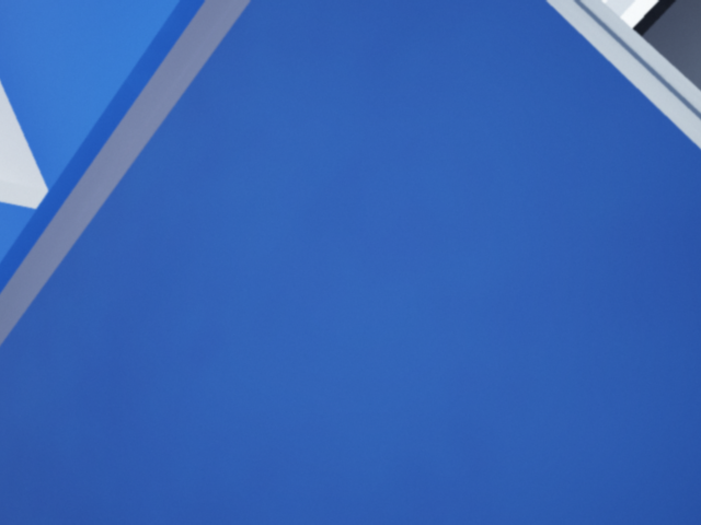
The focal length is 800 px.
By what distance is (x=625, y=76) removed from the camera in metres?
0.458

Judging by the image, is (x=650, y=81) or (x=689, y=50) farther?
(x=689, y=50)

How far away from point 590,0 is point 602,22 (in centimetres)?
1.7

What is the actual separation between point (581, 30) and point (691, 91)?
78 millimetres

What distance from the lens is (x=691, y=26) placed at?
2.482ft

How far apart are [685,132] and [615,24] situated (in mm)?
79

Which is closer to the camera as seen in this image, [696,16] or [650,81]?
[650,81]

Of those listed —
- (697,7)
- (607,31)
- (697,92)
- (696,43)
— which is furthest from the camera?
(696,43)

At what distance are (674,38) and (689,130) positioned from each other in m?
0.371

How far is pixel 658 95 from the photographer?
446 millimetres

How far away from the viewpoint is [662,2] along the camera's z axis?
710 millimetres

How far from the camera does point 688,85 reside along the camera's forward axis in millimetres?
436

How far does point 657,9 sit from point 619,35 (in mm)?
291

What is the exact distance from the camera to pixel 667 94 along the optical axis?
44.3 cm

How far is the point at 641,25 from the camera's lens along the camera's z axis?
719mm

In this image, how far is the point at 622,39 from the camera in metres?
0.462

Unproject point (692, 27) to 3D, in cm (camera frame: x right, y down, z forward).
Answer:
(32.7, -22.4, 75.9)

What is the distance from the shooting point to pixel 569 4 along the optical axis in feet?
1.583

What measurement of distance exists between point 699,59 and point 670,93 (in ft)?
1.430

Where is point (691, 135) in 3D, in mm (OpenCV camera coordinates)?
(186, -69, 433)

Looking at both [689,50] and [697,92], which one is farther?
[689,50]

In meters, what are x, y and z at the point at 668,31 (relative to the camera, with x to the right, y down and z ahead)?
(0.295, -0.215, 0.738)

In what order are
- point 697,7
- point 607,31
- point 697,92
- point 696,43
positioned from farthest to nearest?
point 696,43, point 697,7, point 607,31, point 697,92
